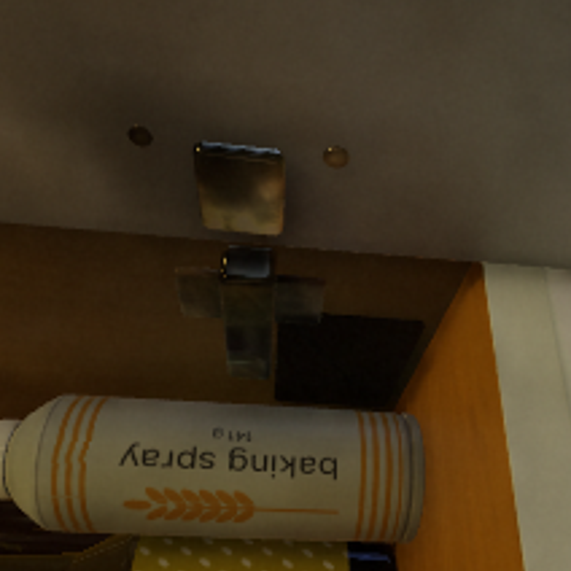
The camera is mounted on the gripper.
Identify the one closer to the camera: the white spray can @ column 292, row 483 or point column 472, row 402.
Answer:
point column 472, row 402
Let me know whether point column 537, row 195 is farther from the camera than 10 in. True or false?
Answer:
False
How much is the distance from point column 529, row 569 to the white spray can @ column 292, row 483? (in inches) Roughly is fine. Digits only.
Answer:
4
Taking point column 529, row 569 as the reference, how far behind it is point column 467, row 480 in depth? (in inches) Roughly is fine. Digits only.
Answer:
2
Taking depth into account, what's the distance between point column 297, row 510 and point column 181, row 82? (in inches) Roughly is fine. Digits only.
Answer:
6
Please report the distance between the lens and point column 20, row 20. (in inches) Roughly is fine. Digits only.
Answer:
5
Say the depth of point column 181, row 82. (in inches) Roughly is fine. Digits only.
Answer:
5
